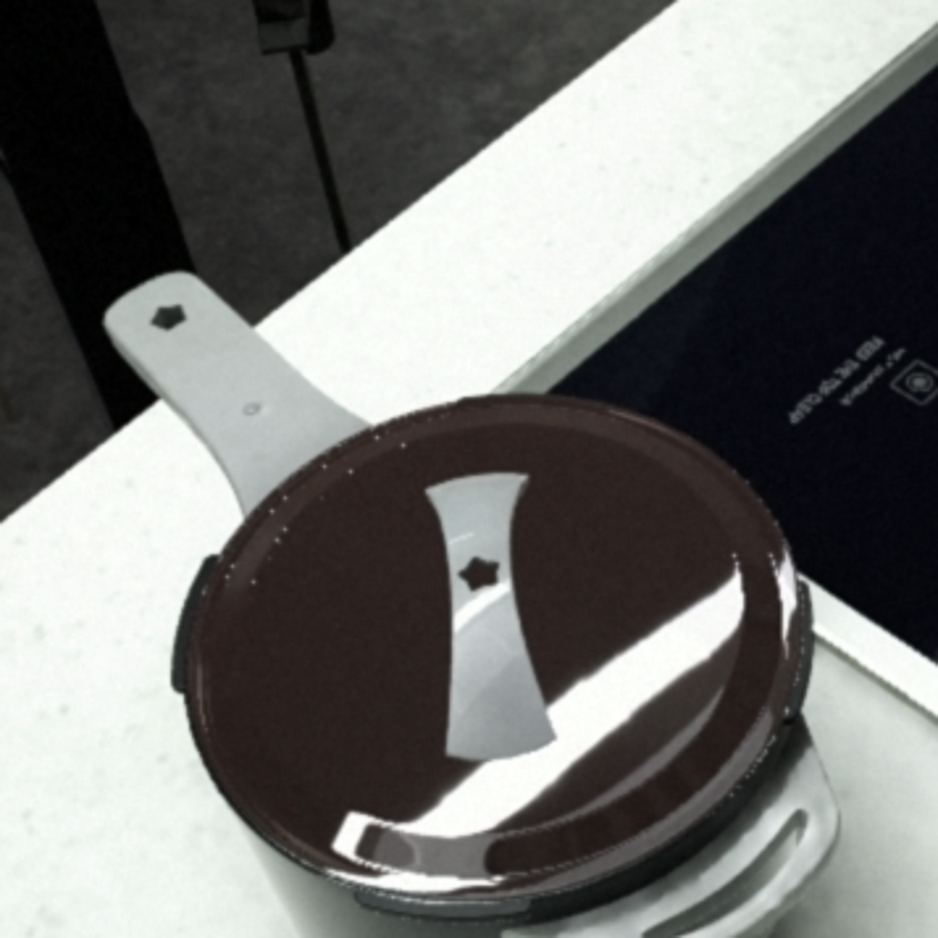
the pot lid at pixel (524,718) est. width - 4.4 in.
